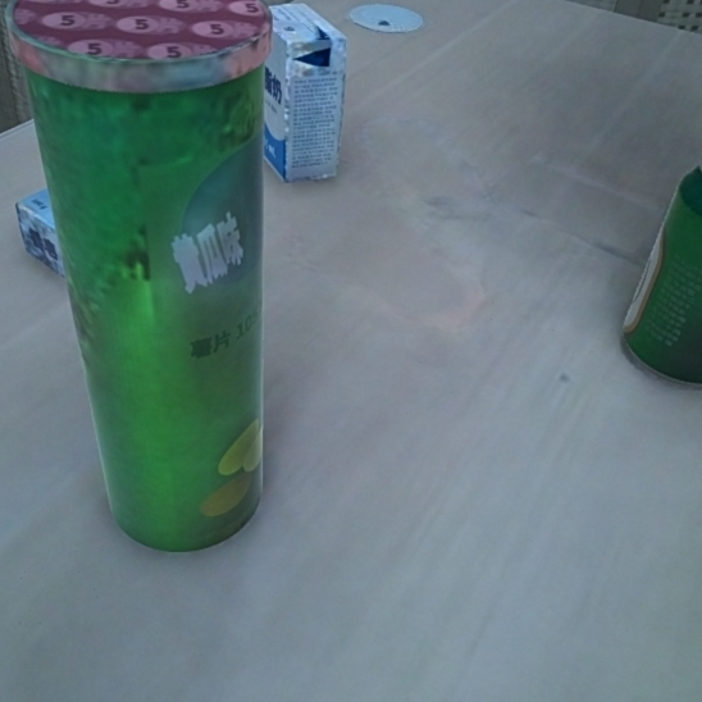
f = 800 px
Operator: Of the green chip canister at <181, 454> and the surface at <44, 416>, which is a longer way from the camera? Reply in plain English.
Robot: My answer is the surface at <44, 416>.
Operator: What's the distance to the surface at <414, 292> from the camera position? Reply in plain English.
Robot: 47.3 cm from the camera.
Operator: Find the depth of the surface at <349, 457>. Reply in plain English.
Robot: Approximately 37.5 cm.
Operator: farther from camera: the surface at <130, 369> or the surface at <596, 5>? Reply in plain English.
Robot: It would be the surface at <596, 5>.
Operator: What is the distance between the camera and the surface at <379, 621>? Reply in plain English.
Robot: That's 31.5 cm.
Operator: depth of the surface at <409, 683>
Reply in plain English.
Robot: The camera is 29.7 cm from the surface at <409, 683>.
